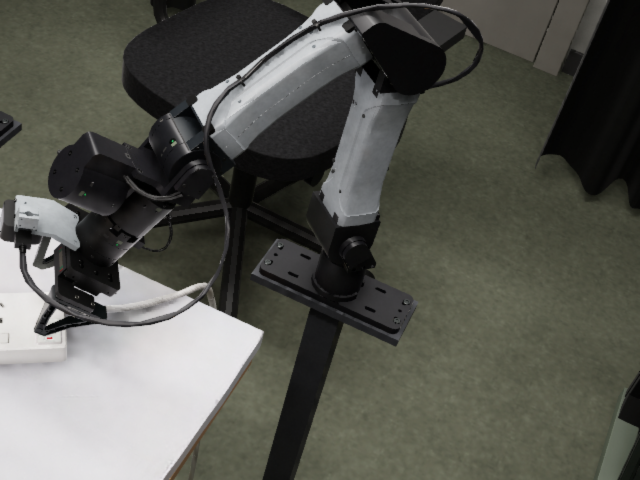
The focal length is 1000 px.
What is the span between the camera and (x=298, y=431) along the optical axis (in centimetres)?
149.4

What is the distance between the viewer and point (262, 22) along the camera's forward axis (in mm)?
2092

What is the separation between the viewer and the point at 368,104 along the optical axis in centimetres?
107.8

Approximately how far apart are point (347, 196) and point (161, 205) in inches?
9.08

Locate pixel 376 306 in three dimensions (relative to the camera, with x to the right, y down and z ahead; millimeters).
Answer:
(73, 86, 1293)

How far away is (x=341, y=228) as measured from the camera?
1.181 metres

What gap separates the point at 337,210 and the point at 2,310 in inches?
15.87

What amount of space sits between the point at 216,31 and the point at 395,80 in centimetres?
107.8

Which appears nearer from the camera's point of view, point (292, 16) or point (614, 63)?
point (292, 16)

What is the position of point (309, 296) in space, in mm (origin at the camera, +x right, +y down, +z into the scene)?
(-14, 73, 1296)

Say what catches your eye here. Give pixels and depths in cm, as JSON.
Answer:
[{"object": "white power cord", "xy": [200, 286], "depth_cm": 126.8}]

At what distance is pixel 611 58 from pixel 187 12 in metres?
1.101

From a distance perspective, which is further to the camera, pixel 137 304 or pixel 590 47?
pixel 590 47

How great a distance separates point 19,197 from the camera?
105.5cm

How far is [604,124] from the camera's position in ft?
8.431

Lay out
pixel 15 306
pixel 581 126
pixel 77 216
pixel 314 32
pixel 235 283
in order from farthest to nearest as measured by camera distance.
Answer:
pixel 581 126 > pixel 235 283 > pixel 15 306 > pixel 77 216 > pixel 314 32

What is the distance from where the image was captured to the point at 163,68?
1.907m

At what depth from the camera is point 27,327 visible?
44.95 inches
